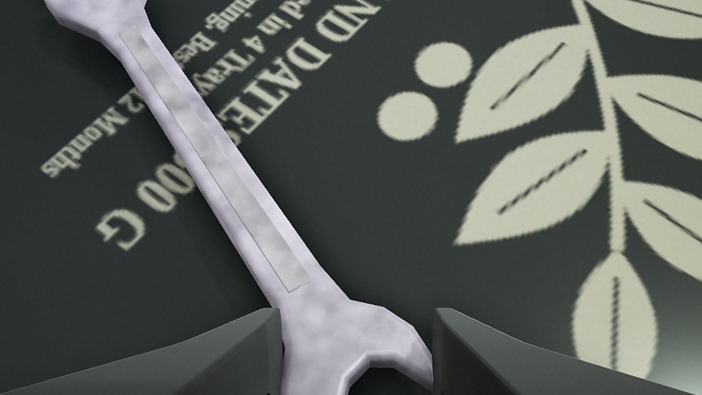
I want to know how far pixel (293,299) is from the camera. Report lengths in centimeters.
About 13.6 centimeters.
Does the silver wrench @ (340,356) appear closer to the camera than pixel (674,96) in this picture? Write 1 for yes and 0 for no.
1
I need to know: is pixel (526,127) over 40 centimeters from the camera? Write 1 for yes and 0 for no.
0
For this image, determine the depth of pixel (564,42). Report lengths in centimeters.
17.8 centimeters.
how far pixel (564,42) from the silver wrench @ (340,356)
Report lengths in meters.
About 0.087 meters, straight-line.
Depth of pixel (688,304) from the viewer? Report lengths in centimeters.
Roughly 14.7 centimeters.
